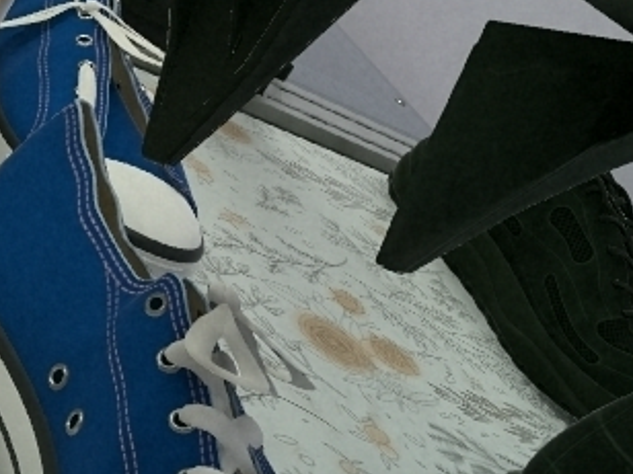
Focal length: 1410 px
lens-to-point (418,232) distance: 15.7 inches
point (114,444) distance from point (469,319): 17.1 inches
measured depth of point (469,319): 30.3 inches
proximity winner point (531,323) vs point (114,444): point (114,444)
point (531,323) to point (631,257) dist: 2.9 inches
